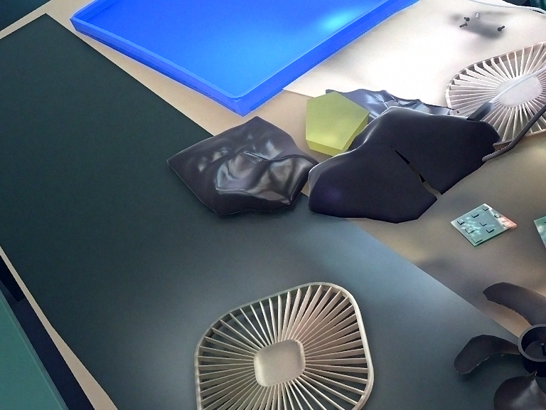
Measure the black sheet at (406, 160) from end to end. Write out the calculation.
Actual span ≈ 16.4 cm
Edges: (335, 217), (462, 116)
Span in the image = √((462 − 335)² + (217 − 116)²) = 162 px
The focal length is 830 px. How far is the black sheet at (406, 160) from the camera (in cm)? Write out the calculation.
Depth = focal length × actual span ÷ span in the image = 830 × 16.4 ÷ 162 = 84.0 cm
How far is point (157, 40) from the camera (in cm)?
126.2
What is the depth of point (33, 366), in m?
0.82
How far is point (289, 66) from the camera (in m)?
1.04
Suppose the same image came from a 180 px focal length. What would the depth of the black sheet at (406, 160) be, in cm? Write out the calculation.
Depth = focal length × actual span ÷ span in the image = 180 × 16.4 ÷ 162 = 18.2 cm
